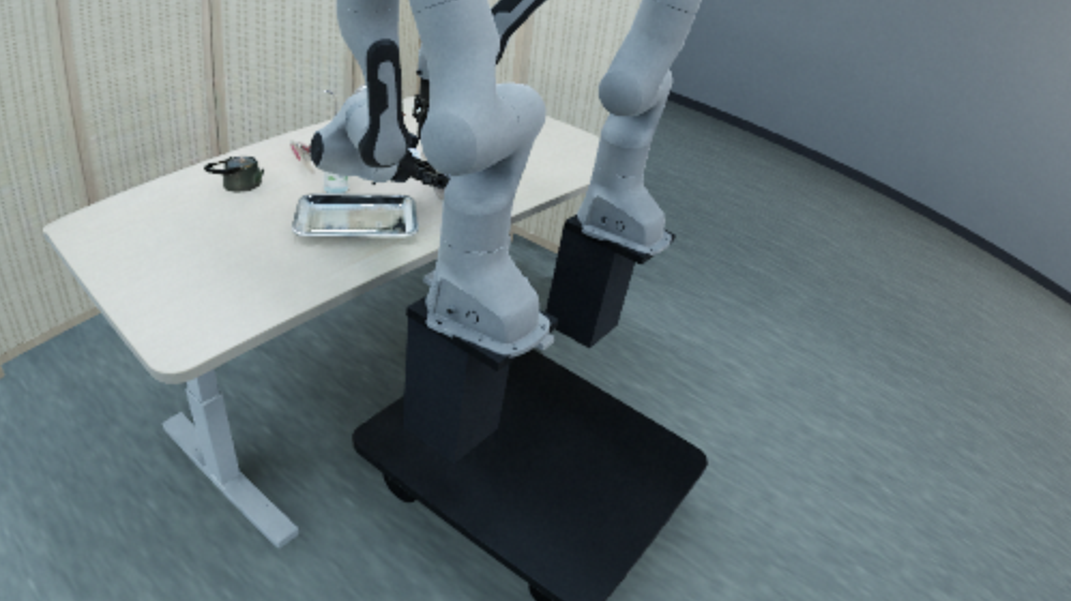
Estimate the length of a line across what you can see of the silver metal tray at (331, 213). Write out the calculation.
True size ≈ 26.2 cm
Edges: (294, 215), (416, 215)
Size in pixels = 416 − 294 = 122 px
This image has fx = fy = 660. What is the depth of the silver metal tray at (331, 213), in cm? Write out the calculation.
Depth = focal length × true size ÷ size in pixels = 660 × 26.2 ÷ 122 = 141.7 cm
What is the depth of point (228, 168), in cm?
138.9
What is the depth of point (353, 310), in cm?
229.4
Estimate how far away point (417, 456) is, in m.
1.56
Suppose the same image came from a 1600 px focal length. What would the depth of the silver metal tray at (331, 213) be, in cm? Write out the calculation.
Depth = focal length × true size ÷ size in pixels = 1600 × 26.2 ÷ 122 = 343.6 cm
